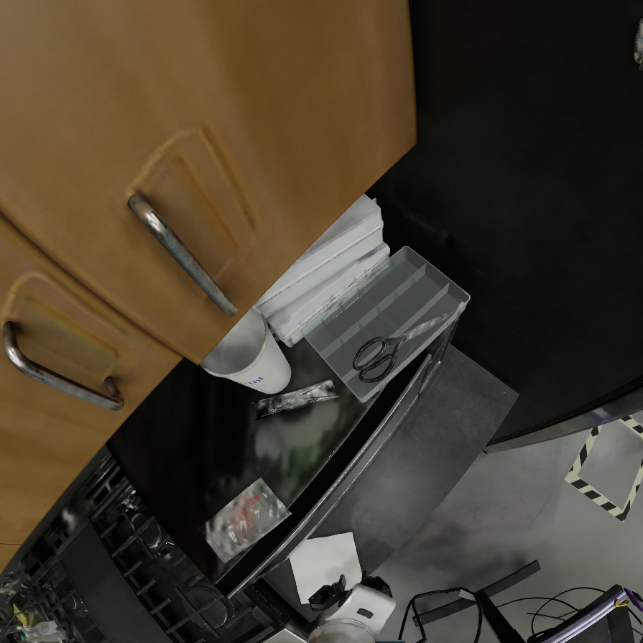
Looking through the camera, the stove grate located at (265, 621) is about 45.9 centimeters away.
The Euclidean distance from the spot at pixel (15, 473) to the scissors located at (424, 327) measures 48.5 centimeters.
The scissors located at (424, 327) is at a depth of 41.7 centimeters.
